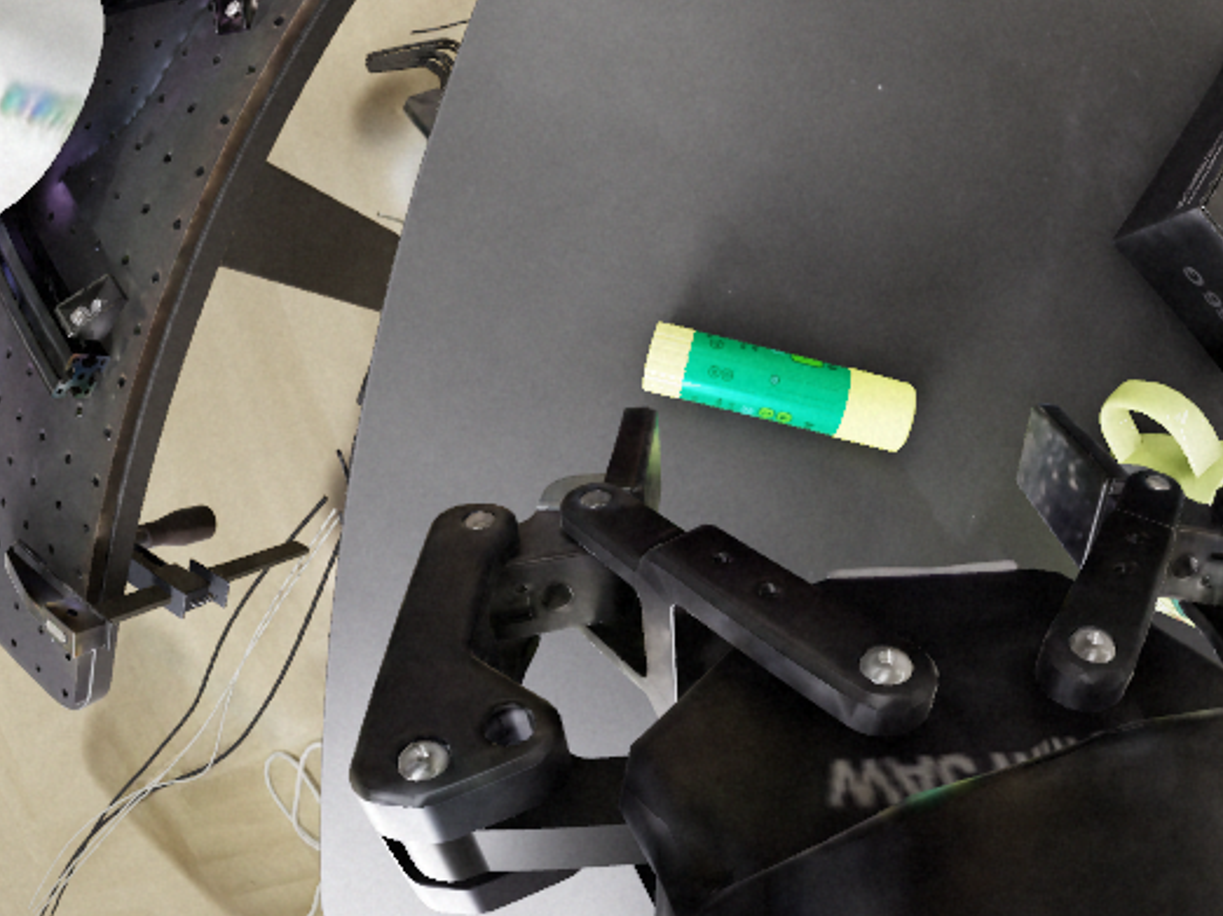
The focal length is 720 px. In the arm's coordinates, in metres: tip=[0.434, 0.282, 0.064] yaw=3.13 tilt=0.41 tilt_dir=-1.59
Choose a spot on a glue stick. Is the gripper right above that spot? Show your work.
Glue stick: at (802, 387)
Where the gripper would land: (783, 413)
Error right in the image ~ 0.007 m
Error up in the image ~ 0.011 m
Image right, in the arm's axes = (cos(yaw), sin(yaw)) = (cos(3.13), sin(3.13)) = (-1.000, 0.012)
Image up, in the arm's axes = (-sin(yaw), cos(yaw)) = (-0.012, -1.000)
Move = error right * image right + error up * image up = 0.007 * (-1.000, 0.012) + 0.011 * (-0.012, -1.000) = (-0.007, -0.011) m
Goal = tip + move = (0.434, 0.282) + (-0.007, -0.011) = (0.427, 0.271) m
Distance to move = sqrt((-0.007)**2 + (-0.011)**2) = 0.013 m
Lined up (within 0.02 m)? 0.013 < 0.02, so yes
